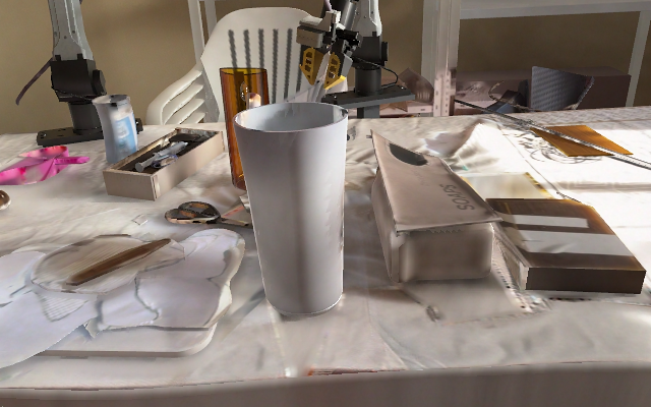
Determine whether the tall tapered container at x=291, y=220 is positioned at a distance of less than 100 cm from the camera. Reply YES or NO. YES
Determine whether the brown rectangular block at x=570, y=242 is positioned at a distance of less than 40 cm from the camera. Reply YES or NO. NO
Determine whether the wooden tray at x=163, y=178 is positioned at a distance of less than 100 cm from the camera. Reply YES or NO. YES
